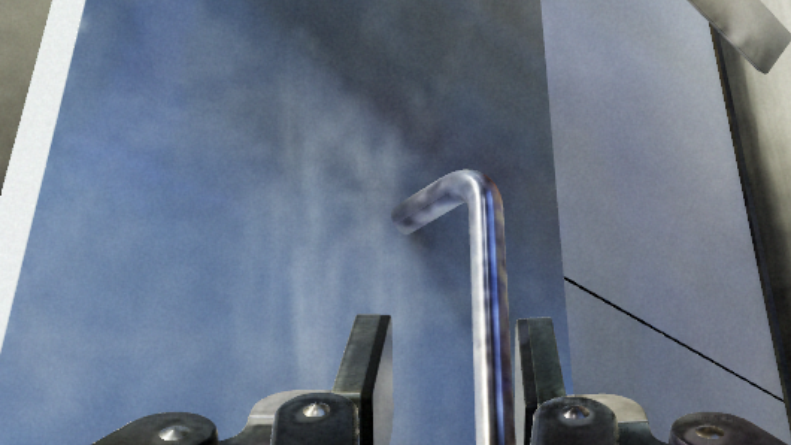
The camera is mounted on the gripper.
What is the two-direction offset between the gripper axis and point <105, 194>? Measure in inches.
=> It's 2.6in to the left and 1.2in up.
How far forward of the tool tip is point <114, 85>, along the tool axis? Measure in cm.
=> I'd say 2.9cm.
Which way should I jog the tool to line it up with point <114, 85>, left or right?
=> My answer: left.
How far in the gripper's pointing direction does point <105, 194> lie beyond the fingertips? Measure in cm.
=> Approximately 1.1cm.
